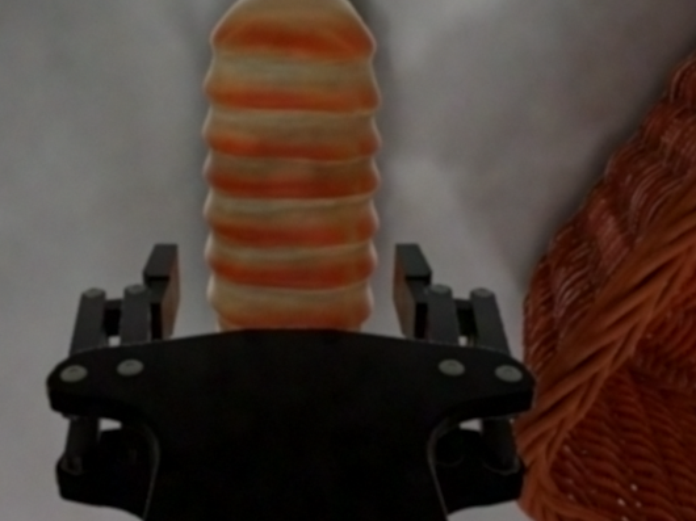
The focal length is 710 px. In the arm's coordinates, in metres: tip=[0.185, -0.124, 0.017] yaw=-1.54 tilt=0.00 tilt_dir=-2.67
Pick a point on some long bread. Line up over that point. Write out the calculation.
Long bread: at (292, 36)
Where the gripper would land: (284, 213)
Error right in the image ~ 0.003 m
Error up in the image ~ 0.061 m
Image right, in the arm's axes = (cos(yaw), sin(yaw)) = (cos(-1.54), sin(-1.54)) = (0.031, -1.000)
Image up, in the arm's axes = (-sin(yaw), cos(yaw)) = (1.000, 0.031)
Move = error right * image right + error up * image up = 0.003 * (0.031, -1.000) + 0.061 * (1.000, 0.031) = (0.061, -0.001) m
Target = tip + move = (0.185, -0.124) + (0.061, -0.001) = (0.246, -0.125) m
Distance to move = sqrt(0.061**2 + (-0.001)**2) = 0.061 m
Already lined up (within 0.02 m)? 0.061 >= 0.02, so no
